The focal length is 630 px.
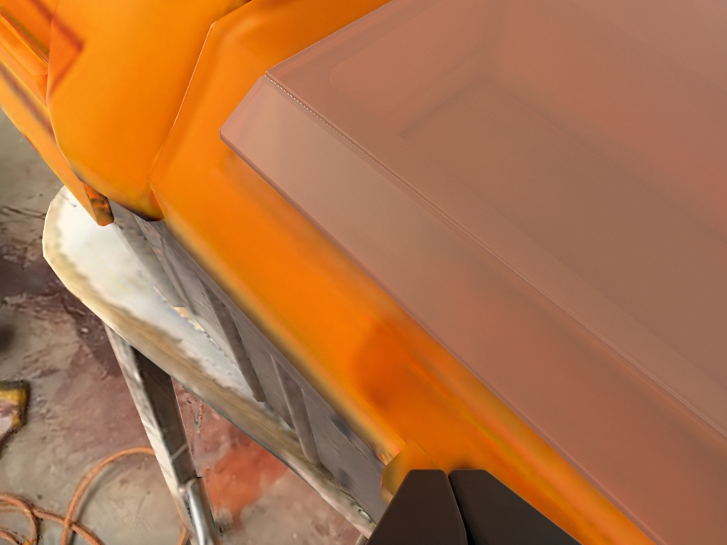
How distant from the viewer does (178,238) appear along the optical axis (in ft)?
0.418

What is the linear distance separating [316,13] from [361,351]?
0.057 metres

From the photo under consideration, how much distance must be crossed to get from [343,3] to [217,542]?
0.568 meters

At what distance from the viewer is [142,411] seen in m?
0.450

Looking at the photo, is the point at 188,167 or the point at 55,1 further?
the point at 55,1

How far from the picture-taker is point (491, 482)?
64mm

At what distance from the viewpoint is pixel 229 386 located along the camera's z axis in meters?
0.268

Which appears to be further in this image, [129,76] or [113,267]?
[113,267]

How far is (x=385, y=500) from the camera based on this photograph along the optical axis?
0.309ft

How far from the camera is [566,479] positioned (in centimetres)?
8.0

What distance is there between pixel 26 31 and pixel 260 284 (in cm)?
8.8

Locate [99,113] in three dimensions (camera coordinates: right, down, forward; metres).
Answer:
(-0.050, -0.030, 0.119)

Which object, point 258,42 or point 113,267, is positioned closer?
point 258,42

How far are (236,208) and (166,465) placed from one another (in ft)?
1.606

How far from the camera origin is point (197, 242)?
0.116 meters

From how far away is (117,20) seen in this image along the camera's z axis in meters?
0.117

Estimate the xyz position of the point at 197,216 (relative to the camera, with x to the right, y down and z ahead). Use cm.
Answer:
(-2.9, -1.0, 11.1)

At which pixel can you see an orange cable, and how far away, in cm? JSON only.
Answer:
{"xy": [30, 513], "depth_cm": 86.6}
